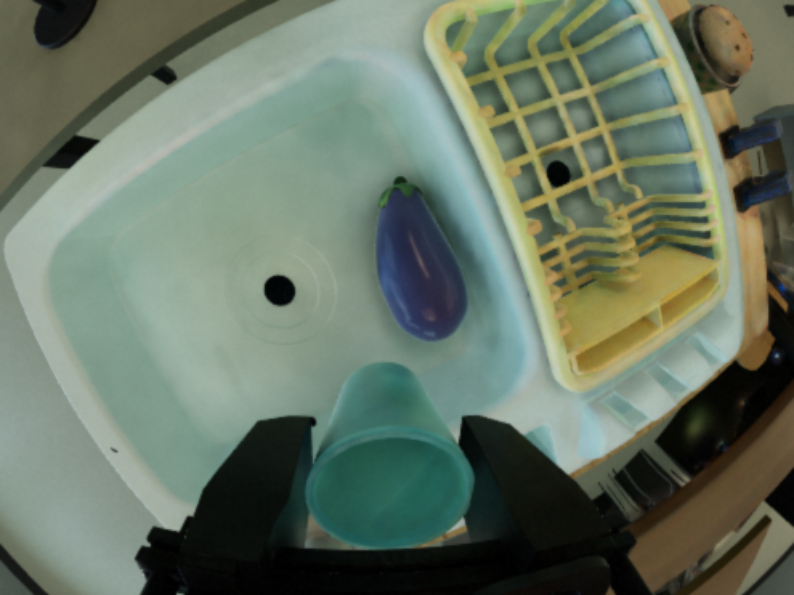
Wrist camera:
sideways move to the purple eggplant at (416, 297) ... 1.7 centimeters right
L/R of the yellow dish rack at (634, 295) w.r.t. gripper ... right
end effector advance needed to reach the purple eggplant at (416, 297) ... 7.5 centimeters
